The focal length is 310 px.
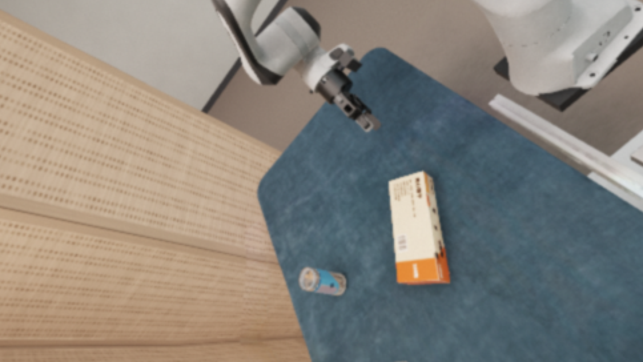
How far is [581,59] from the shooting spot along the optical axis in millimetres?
535

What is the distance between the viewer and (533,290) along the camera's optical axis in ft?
1.788

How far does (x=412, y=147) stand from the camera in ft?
2.624

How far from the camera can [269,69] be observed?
62.9 centimetres

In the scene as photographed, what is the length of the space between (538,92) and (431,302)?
0.464 meters

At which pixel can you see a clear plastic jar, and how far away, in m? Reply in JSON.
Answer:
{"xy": [334, 282], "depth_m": 0.772}

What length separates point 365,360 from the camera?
710 millimetres

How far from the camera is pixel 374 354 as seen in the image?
699 mm

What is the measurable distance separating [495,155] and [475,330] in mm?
338

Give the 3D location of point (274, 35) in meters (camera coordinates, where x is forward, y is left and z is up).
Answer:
(0.612, 0.094, 0.295)

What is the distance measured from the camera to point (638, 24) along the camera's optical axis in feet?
1.736

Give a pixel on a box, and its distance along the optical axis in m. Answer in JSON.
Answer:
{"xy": [416, 230], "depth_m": 0.665}

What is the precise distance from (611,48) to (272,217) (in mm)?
955

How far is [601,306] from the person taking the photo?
0.484m

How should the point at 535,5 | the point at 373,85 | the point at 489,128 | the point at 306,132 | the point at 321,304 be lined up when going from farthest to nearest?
the point at 306,132 → the point at 373,85 → the point at 321,304 → the point at 489,128 → the point at 535,5

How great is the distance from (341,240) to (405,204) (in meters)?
0.233

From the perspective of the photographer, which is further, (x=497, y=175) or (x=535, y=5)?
(x=497, y=175)

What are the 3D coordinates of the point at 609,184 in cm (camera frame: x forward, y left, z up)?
(95.6, -86.2, -0.7)

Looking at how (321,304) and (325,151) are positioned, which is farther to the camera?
(325,151)
